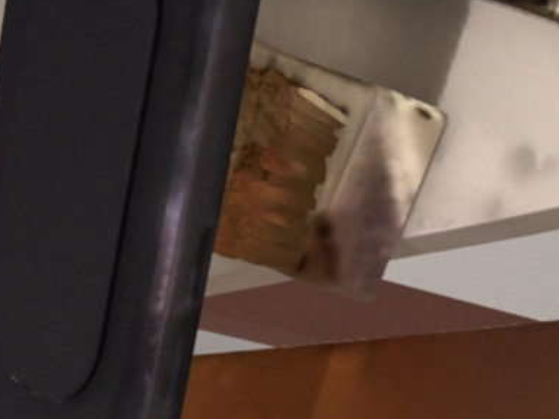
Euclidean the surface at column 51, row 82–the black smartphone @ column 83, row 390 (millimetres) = 77
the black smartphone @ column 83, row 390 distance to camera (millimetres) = 598
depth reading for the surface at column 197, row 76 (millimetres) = 564
